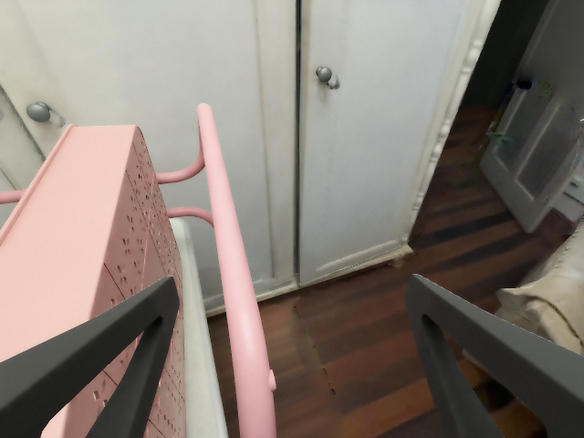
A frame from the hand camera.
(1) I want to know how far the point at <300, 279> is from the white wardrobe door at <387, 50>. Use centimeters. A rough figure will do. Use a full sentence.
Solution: In the real scene, the point at <300, 279> and the white wardrobe door at <387, 50> are separated by 81 cm, point to point.
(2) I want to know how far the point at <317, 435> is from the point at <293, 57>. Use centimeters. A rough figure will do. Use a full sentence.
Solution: In the real scene, the point at <317, 435> and the point at <293, 57> are separated by 108 cm, point to point.
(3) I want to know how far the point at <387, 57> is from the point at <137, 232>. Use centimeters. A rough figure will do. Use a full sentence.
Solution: In the real scene, the point at <387, 57> and the point at <137, 232> are separated by 71 cm, point to point.
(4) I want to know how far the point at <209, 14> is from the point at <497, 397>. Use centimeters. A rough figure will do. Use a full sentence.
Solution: In the real scene, the point at <209, 14> and the point at <497, 397> are separated by 140 cm, point to point.
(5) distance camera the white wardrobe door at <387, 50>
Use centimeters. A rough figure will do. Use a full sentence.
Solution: From where the picture was taken, the white wardrobe door at <387, 50> is about 72 cm away.
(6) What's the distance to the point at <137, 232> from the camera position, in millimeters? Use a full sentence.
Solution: Measured from the camera, the point at <137, 232> is 298 mm away.
